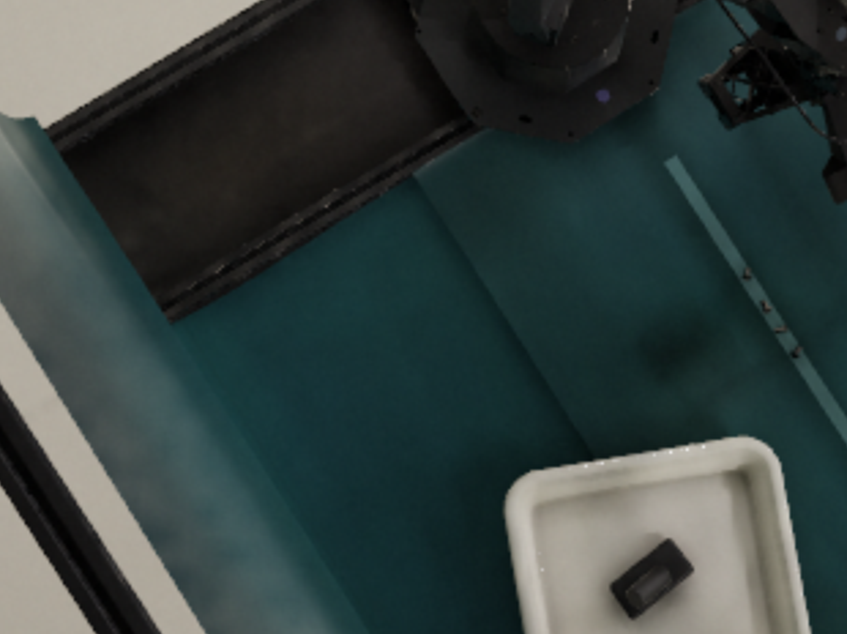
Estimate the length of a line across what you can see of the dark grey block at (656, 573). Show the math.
Physical size: about 6.4 cm
Edges: (619, 603), (682, 553)
Apparent size = sqrt((682 - 619)^2 + (603 - 553)^2) = 80 px
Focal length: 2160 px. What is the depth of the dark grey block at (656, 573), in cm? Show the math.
Distance = focal length * physical size / apparent size = 2160 * 6.4 / 80 = 172.8 cm
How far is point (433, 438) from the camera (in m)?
1.75
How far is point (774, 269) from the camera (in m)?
1.79
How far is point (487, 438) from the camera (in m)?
1.75
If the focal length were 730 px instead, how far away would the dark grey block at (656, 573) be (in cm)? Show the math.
Distance = focal length * physical size / apparent size = 730 * 6.4 / 80 = 58.4 cm
